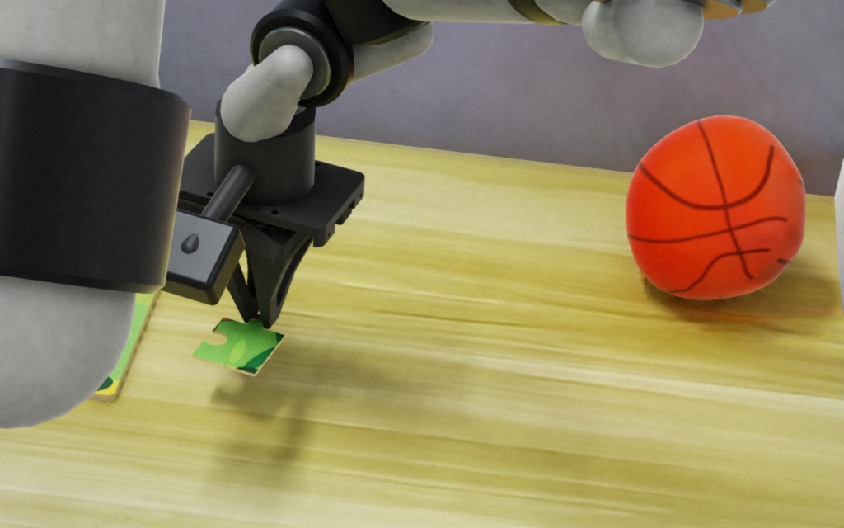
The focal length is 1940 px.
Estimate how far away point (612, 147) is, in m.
1.387
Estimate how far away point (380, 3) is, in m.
0.986
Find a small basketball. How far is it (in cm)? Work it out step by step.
Pixel: (716, 209)
Edge pixels: (715, 115), (715, 299)
Span in pixels = 299 - 115 = 184 px
Physical span: about 11.7 cm
Depth = focal length * physical span / span in pixels = 1940 * 11.7 / 184 = 123.4 cm
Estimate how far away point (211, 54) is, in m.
1.382
